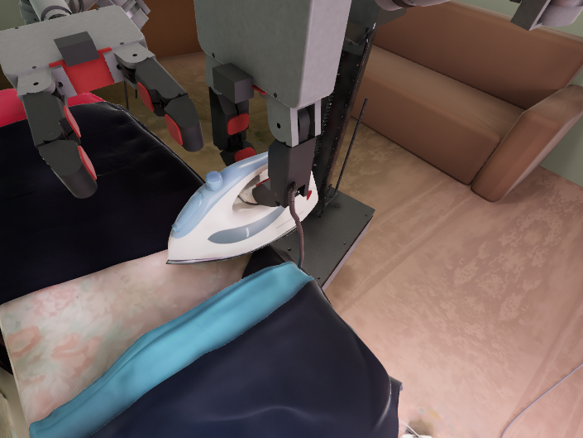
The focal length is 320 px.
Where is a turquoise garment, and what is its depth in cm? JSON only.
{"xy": [119, 394], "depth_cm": 31.3}
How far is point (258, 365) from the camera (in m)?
0.347
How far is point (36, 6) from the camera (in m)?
0.487
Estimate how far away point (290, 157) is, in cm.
33.8
